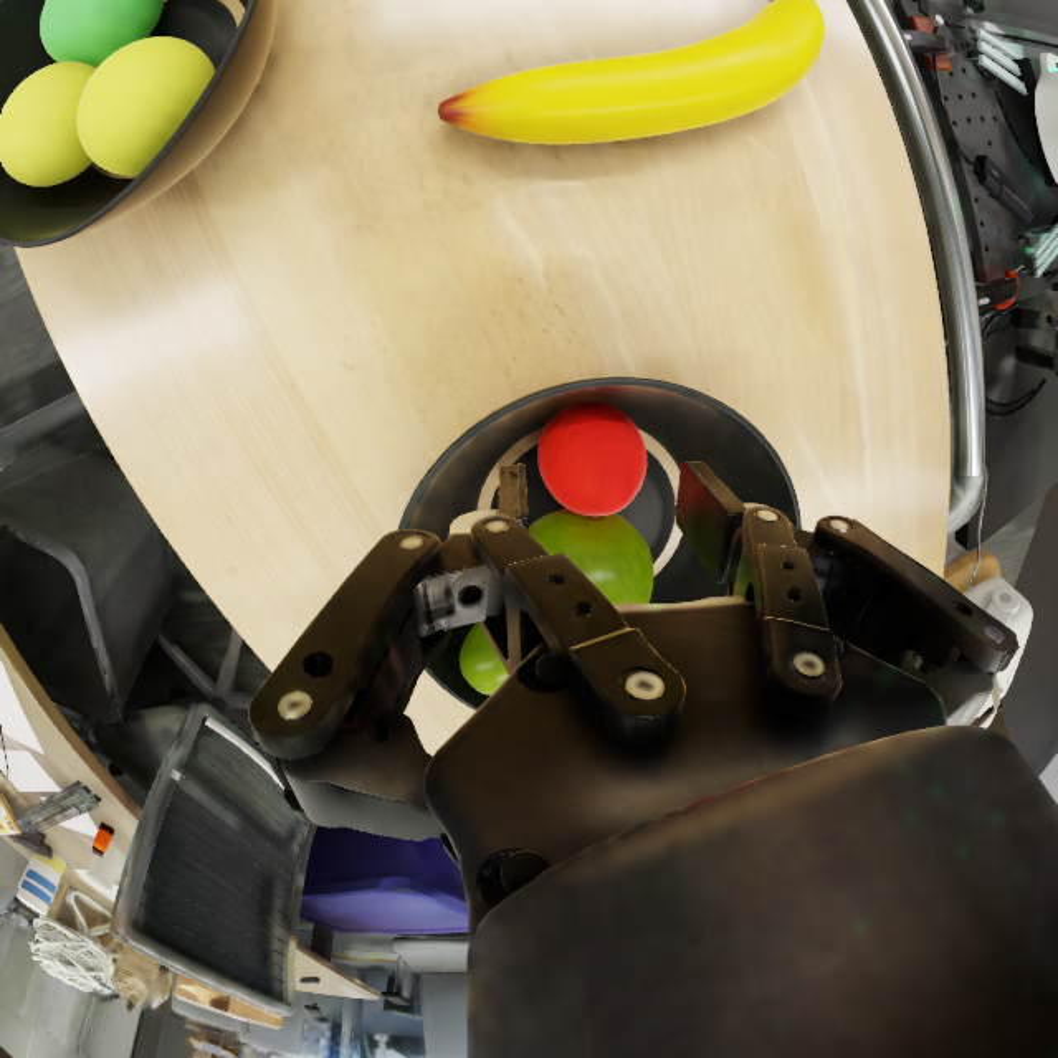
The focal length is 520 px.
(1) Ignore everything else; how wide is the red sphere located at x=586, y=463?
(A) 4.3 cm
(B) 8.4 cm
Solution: A
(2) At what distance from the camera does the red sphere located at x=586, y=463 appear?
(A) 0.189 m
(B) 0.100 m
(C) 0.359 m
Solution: A
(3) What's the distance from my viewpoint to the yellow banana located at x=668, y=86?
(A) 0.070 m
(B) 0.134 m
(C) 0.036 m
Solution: B
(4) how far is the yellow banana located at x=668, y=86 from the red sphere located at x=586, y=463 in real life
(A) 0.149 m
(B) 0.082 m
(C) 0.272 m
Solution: A
